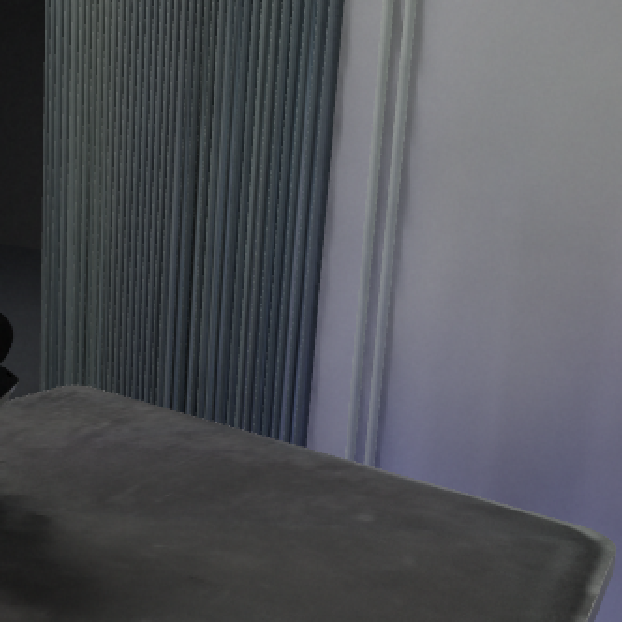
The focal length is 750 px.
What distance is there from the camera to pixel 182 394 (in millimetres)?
1877

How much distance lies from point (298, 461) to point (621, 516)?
0.81 metres

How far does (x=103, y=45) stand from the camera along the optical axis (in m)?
1.87

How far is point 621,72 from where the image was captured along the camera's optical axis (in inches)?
53.15

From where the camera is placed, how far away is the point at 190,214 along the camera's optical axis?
1.79 metres

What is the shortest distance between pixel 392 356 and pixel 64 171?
102.9cm

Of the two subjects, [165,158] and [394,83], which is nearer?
[394,83]

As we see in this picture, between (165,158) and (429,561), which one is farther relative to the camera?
(165,158)

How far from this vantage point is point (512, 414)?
151.0cm

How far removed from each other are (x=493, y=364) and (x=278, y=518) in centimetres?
86.2

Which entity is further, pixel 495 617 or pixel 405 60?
pixel 405 60

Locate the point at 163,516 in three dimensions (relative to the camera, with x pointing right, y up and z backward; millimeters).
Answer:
(-146, -202, -728)

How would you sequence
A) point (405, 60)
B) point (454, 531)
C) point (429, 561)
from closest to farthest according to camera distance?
point (429, 561) → point (454, 531) → point (405, 60)

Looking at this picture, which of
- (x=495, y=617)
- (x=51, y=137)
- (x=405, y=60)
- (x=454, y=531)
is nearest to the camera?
(x=495, y=617)

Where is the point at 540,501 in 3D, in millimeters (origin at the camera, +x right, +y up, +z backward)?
(433, -365, -1504)

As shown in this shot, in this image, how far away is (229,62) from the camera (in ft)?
5.56

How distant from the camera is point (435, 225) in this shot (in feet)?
5.04

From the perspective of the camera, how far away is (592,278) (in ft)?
4.63

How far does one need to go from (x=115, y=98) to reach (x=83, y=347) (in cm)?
67.6

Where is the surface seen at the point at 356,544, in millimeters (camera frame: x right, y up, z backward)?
(41, -218, -713)

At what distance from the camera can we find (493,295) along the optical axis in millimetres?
1498

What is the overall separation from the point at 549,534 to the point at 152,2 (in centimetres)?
152.0

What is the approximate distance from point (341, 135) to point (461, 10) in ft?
1.08
